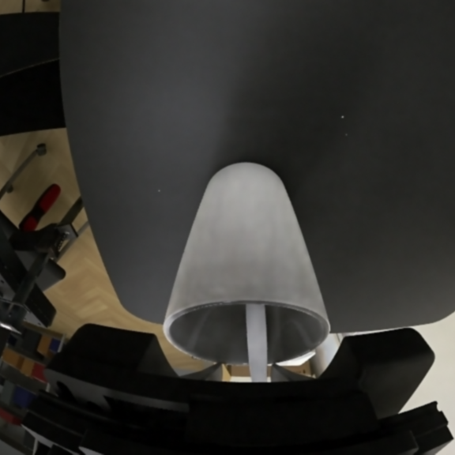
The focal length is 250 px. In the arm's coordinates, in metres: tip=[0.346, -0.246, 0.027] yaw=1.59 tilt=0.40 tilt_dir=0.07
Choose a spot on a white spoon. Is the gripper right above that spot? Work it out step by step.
White spoon: pixel (257, 339)
Spot straight below the gripper: (246, 348)
Error right in the image ≈ 0.007 m
Error up in the image ≈ 0.008 m
Image right, in the arm's axes = (cos(yaw), sin(yaw)) = (cos(1.59), sin(1.59)) = (-0.019, 1.000)
Image up, in the arm's axes = (-sin(yaw), cos(yaw)) = (-1.000, -0.019)
Move = error right * image right + error up * image up = 0.007 * (-0.019, 1.000) + 0.008 * (-1.000, -0.019) = (-0.008, 0.007) m
New position = tip + move = (0.346, -0.246) + (-0.008, 0.007) = (0.338, -0.239) m
Length of the move = sqrt((-0.008)^2 + 0.007^2) = 0.011 m
Lined up (within 0.02 m)? 0.011 < 0.02, so yes
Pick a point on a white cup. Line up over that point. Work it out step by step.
White cup: pixel (229, 232)
Spot straight below the gripper: (246, 348)
Error right in the image ≈ -0.009 m
Error up in the image ≈ 0.078 m
Image right, in the arm's axes = (cos(yaw), sin(yaw)) = (cos(1.59), sin(1.59)) = (-0.019, 1.000)
Image up, in the arm's axes = (-sin(yaw), cos(yaw)) = (-1.000, -0.019)
Move = error right * image right + error up * image up = -0.009 * (-0.019, 1.000) + 0.078 * (-1.000, -0.019) = (-0.078, -0.010) m
New position = tip + move = (0.346, -0.246) + (-0.078, -0.010) = (0.268, -0.256) m
Length of the move = sqrt((-0.078)^2 + (-0.010)^2) = 0.079 m
Lined up to begin with (within 0.02 m)? 0.079 >= 0.02, so no
